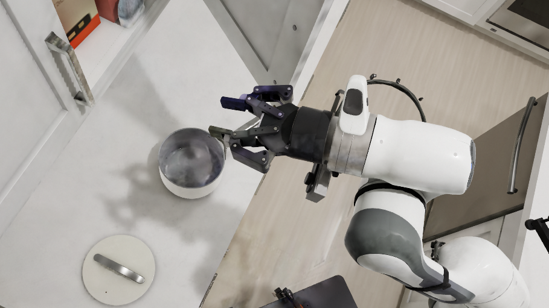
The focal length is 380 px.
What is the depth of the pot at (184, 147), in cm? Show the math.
Physical size: about 21.7 cm
Opposite edges: (182, 197), (198, 128)
Size in the image = sqrt((198 - 182)^2 + (197 - 128)^2) = 71 px
Distance = focal length * physical size / size in the image = 380 * 21.7 / 71 = 116.1 cm
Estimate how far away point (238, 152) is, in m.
0.54
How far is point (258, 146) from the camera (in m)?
0.57
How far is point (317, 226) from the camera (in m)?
2.25
